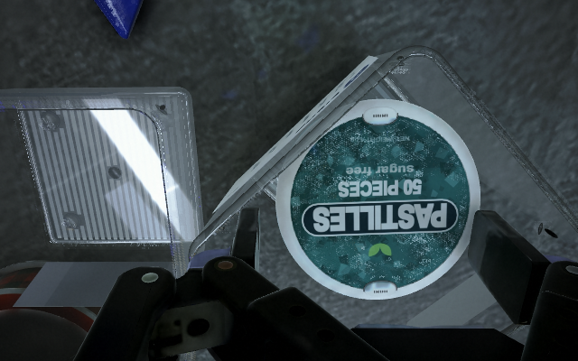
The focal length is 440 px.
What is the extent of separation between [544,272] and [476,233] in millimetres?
36

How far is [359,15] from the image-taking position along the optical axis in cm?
18.7

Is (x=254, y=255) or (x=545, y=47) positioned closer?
(x=254, y=255)

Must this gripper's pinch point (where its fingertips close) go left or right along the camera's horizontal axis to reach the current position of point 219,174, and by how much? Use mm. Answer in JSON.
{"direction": "left", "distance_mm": 62}

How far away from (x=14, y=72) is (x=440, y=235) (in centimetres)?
19.6

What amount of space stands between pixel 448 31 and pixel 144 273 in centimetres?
15.7

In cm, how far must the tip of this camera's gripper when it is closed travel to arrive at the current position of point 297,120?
5.9

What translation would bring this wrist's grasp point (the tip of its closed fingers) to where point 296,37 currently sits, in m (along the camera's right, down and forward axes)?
(-0.025, -0.078, 0.017)

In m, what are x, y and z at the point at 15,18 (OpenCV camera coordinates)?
(-0.117, -0.069, 0.188)

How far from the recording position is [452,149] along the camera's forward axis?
16.3 cm

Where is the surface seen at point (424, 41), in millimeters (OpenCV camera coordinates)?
(58, -60, 190)

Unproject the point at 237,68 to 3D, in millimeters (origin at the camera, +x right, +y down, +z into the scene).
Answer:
(-23, -50, 196)

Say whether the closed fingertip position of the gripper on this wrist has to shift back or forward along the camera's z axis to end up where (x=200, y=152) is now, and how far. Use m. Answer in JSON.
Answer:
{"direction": "forward", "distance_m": 0.038}

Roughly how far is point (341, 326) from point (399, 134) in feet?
0.305

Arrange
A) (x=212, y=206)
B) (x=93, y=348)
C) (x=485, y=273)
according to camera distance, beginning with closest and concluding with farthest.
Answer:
1. (x=93, y=348)
2. (x=485, y=273)
3. (x=212, y=206)

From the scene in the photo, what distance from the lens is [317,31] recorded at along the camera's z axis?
0.189 metres

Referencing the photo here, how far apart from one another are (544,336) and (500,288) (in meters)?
0.059

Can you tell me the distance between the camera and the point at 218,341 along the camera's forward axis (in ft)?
0.380

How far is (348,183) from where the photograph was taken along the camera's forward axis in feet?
0.542

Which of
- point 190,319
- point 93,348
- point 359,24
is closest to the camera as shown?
point 93,348

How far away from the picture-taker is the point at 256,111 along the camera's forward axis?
203 millimetres

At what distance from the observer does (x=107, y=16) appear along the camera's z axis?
17.9cm

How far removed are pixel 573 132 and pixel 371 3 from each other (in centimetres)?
11.2

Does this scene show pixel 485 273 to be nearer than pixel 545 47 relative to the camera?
Yes

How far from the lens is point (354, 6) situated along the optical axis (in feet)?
0.609

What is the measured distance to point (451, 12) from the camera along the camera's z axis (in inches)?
7.31
